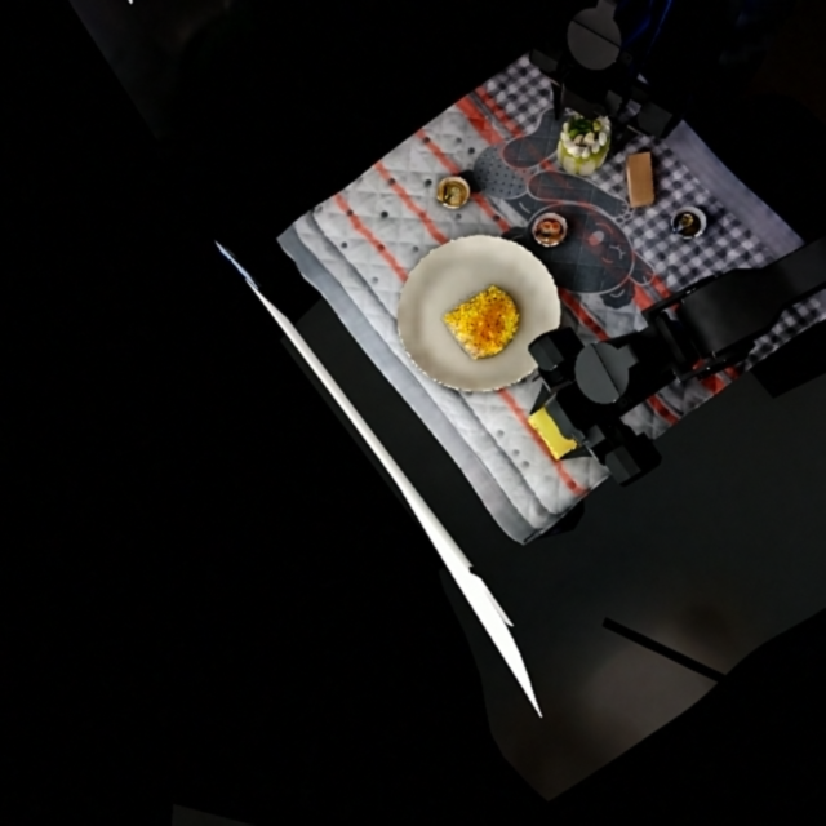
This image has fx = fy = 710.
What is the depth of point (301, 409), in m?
0.83
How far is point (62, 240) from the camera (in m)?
0.54
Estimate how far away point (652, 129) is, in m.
0.79
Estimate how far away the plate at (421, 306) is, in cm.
88.8
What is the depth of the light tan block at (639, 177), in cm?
93.3
